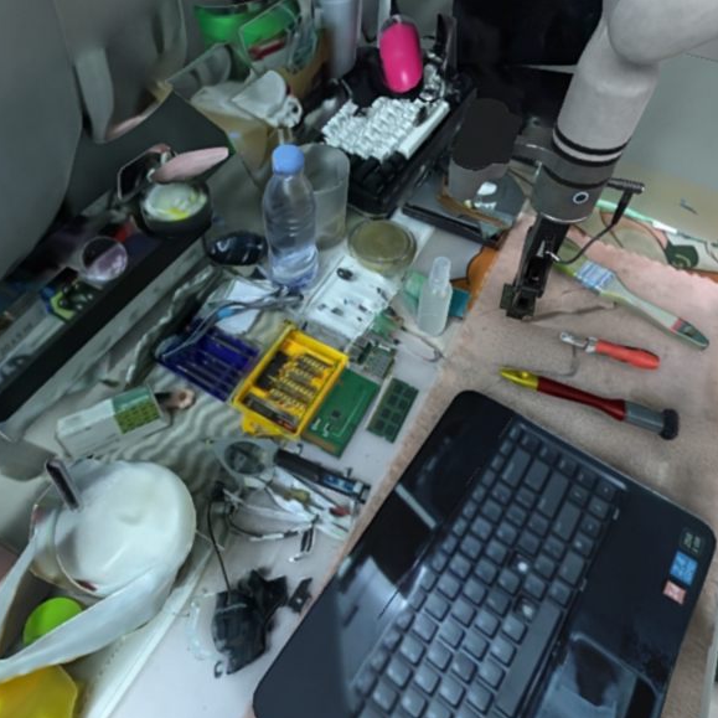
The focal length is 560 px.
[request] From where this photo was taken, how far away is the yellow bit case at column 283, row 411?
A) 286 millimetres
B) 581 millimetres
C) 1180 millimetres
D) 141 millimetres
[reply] B)
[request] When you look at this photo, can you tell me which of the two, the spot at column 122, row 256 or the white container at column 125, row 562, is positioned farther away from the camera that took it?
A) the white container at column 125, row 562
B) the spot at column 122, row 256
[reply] B)
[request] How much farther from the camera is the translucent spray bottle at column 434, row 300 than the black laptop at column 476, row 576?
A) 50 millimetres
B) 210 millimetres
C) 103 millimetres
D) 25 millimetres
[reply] C)
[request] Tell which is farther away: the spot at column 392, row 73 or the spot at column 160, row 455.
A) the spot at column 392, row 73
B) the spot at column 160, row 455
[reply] A)
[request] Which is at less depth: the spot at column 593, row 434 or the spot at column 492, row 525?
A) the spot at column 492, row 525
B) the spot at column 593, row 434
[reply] A)
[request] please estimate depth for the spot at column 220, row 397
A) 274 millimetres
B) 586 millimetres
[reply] B)
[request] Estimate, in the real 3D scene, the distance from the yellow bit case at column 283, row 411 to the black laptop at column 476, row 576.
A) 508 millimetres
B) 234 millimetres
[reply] B)
